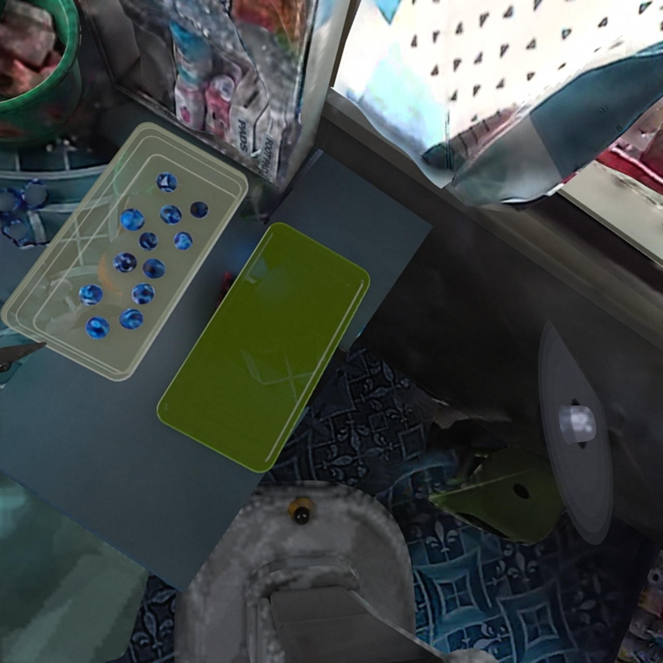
Between the green lid at pixel (x=294, y=280) and the blue ball at pixel (x=134, y=224), how far is it? Report lengths in m.
=> 0.222m.
is the camera less than 1m away from the green lid at pixel (x=294, y=280)
Write 1 for yes and 0 for no.
=> 1
Estimate how far the spot at (x=205, y=4) lies from the spot at (x=350, y=506) in the physical scene. Report lengths in m.
=> 1.009m.
For this photo, is the blue ball at pixel (x=134, y=224) or the spot at (x=339, y=503) closer to the camera?
=> The blue ball at pixel (x=134, y=224).
distance camera the spot at (x=492, y=500)
Report lengths in m.
=> 1.195m.
the spot at (x=350, y=506) or the spot at (x=205, y=4) nearer to camera
=> The spot at (x=205, y=4).
